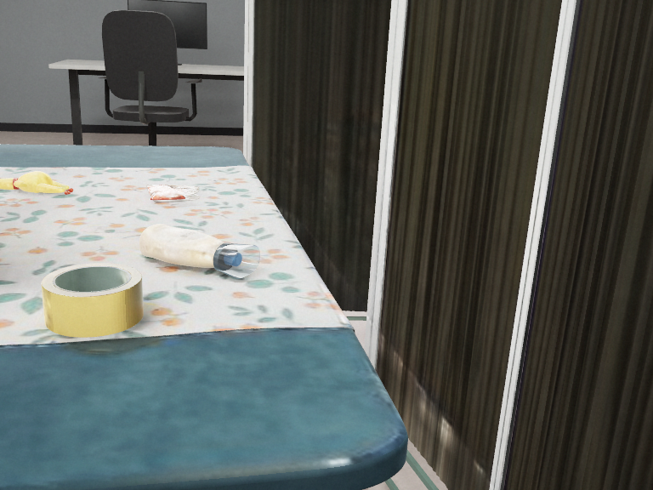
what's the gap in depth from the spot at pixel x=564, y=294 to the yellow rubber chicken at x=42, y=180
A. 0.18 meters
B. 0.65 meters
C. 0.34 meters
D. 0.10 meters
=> C
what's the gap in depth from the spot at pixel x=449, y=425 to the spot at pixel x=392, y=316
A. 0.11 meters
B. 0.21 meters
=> B
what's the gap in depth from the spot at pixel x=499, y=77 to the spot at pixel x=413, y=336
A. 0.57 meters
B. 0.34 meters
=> B
